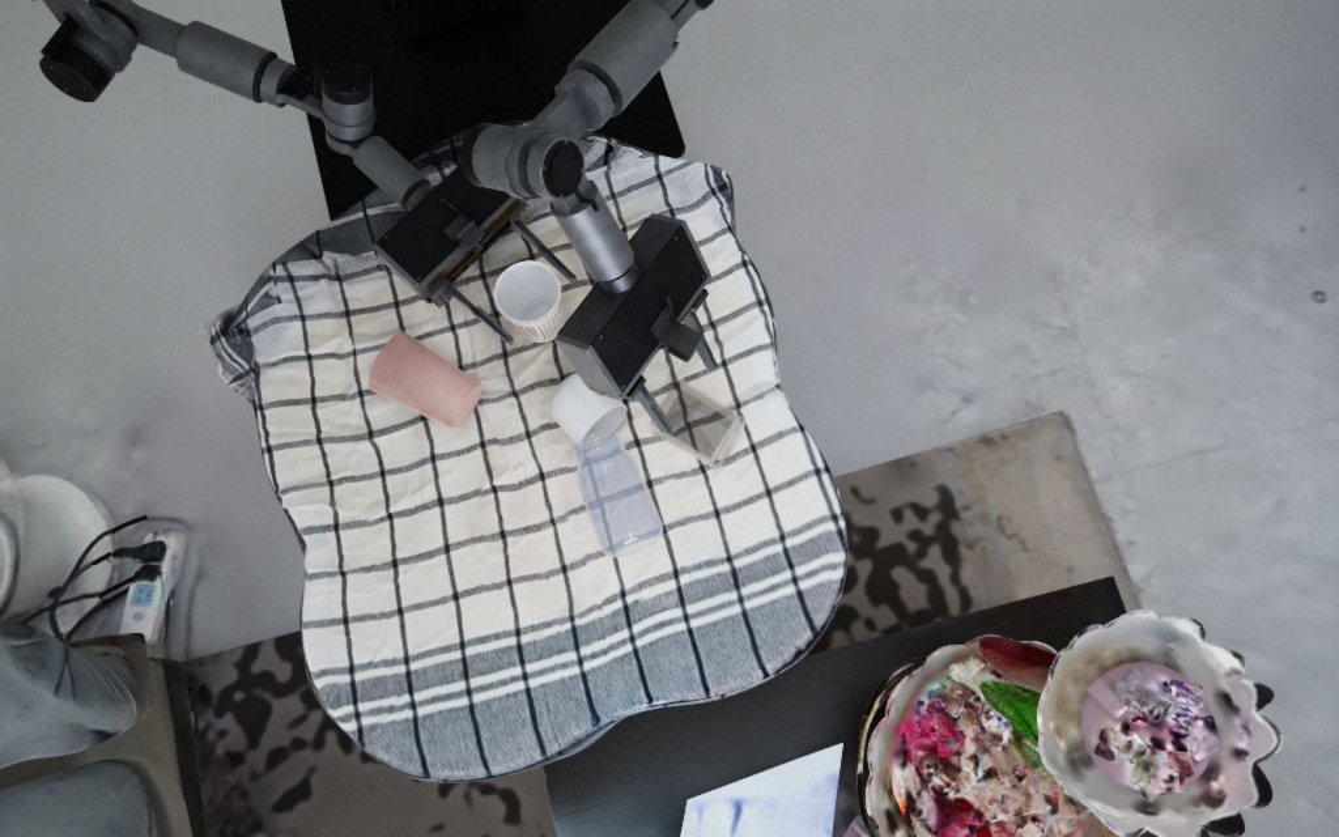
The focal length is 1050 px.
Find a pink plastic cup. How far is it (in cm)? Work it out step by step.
Location: (446, 400)
Edge pixels: (377, 355), (475, 404)
Span in the image = sqrt((475 - 377)**2 + (404 - 355)**2) = 110 px
Physical span ~ 11.9 cm
Distance = focal length * physical span / span in the image = 1050 * 11.9 / 110 = 113.6 cm
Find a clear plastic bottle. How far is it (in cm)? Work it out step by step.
Location: (630, 506)
Edge pixels: (594, 434), (636, 551)
Span in the image = sqrt((636 - 594)**2 + (551 - 434)**2) = 124 px
Physical span ~ 13.2 cm
Distance = focal length * physical span / span in the image = 1050 * 13.2 / 124 = 111.8 cm
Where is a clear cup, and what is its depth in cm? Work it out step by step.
Location: (711, 424)
Edge pixels: (661, 402), (733, 447)
Span in the image = sqrt((733 - 661)**2 + (447 - 402)**2) = 85 px
Physical span ~ 9.3 cm
Distance = focal length * physical span / span in the image = 1050 * 9.3 / 85 = 114.9 cm
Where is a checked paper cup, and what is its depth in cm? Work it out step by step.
Location: (527, 306)
Edge pixels: (495, 305), (560, 299)
Span in the image = sqrt((560 - 495)**2 + (305 - 299)**2) = 65 px
Physical span ~ 7.0 cm
Distance = focal length * physical span / span in the image = 1050 * 7.0 / 65 = 113.1 cm
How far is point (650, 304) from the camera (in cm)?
96.0
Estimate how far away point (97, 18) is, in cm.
112.3
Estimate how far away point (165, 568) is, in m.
1.620
